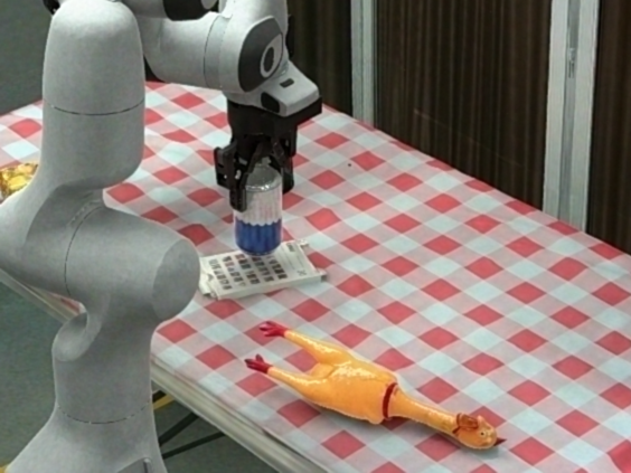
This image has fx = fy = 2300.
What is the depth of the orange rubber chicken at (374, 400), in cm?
282.1
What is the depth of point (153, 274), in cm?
247.6
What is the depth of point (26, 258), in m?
2.538
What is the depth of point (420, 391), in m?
2.897
